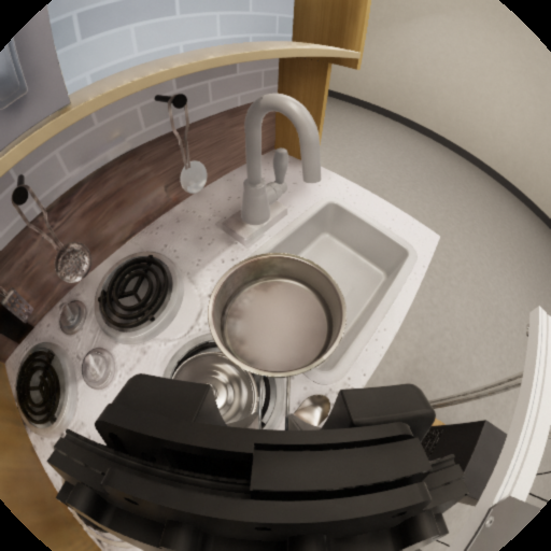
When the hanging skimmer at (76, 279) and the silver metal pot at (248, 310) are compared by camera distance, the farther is the hanging skimmer.
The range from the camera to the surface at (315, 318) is 19 cm.
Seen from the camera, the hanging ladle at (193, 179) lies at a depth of 32 cm.
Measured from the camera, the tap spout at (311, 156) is 21 cm away.
